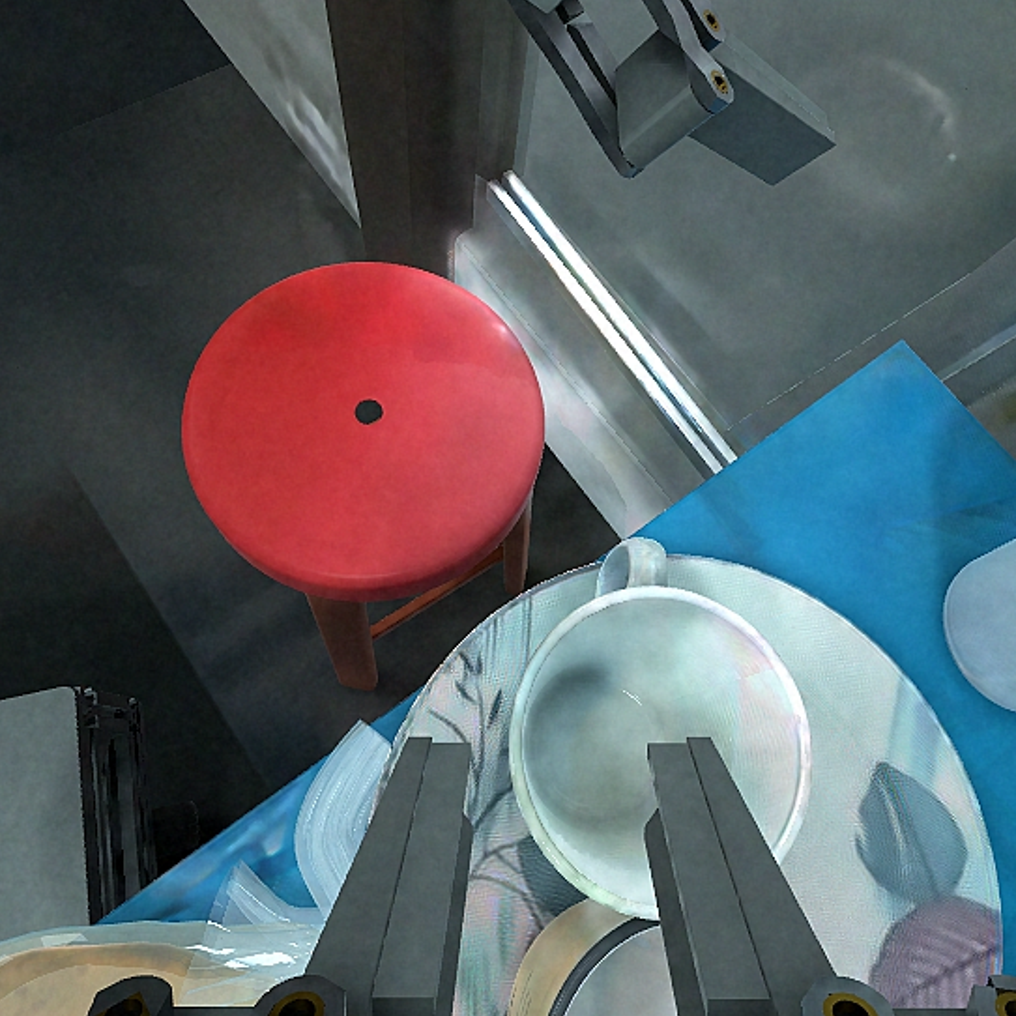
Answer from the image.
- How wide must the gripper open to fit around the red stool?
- 27.2 centimetres
